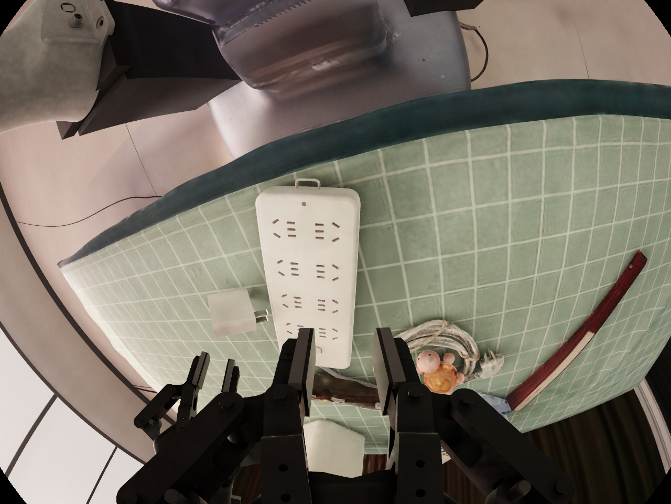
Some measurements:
I need to know: is the white power strip located at 318,246 over 17 cm from the camera?
a) No
b) Yes
b

I need to know: is the dark red folding fan located at 558,362 over 60 cm from the camera?
a) No
b) Yes
a

I need to know: is pixel 466,312 over 20 cm from the camera?
a) Yes
b) No
a

I need to know: is the grey coiled power cord located at 441,325 over 20 cm from the camera?
a) Yes
b) No
a

I need to know: is the white charger located at 237,310 over 20 cm from the camera?
a) Yes
b) No
a

